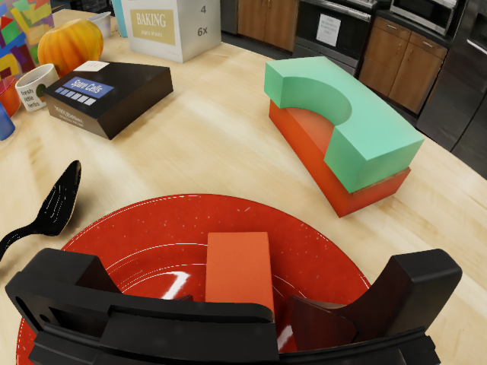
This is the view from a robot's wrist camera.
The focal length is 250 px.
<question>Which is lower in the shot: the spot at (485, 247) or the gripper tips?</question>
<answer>The gripper tips.</answer>
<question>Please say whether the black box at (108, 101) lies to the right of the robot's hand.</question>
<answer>No.</answer>
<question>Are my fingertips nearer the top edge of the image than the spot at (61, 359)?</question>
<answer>Yes.</answer>
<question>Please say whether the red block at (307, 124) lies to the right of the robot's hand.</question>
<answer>Yes.</answer>
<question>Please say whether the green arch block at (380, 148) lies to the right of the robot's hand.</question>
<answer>Yes.</answer>
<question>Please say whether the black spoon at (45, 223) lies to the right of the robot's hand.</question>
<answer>No.</answer>
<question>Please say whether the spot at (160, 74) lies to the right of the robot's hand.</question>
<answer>No.</answer>
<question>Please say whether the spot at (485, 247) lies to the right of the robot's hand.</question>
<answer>Yes.</answer>
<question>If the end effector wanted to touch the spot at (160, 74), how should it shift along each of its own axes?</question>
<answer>4.0 inches left, 5.6 inches up, 8.5 inches forward.</answer>
